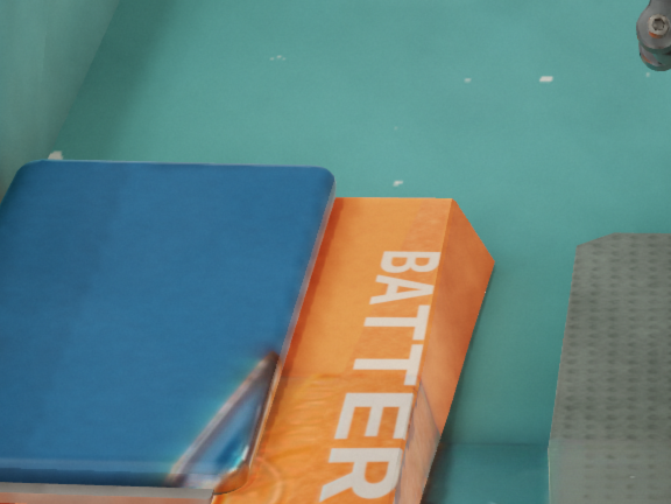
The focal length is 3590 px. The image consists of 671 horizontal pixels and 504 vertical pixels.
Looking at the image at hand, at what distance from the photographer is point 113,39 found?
103.9cm

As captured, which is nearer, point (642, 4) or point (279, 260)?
point (279, 260)

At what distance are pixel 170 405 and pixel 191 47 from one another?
277mm

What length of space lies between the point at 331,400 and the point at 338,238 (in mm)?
87

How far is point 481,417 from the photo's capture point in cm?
81.5

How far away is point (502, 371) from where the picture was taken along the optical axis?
83.5 centimetres

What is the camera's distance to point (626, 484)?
781mm

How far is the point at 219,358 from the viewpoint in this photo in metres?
0.789

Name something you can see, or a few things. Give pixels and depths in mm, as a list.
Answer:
- blue rectangular slab (155, 379): 781 mm

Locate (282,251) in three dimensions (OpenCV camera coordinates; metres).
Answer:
(-0.012, 0.000, 0.839)

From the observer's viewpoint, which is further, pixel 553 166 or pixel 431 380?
pixel 553 166

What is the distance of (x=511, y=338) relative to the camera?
851 mm

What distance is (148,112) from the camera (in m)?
0.987

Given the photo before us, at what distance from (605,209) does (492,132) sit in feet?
0.195

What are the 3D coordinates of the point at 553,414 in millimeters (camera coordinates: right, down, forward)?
(49, 37, 812)

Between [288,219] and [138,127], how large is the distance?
13.3 centimetres

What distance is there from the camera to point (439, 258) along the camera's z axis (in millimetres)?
850

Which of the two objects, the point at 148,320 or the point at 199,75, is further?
the point at 199,75
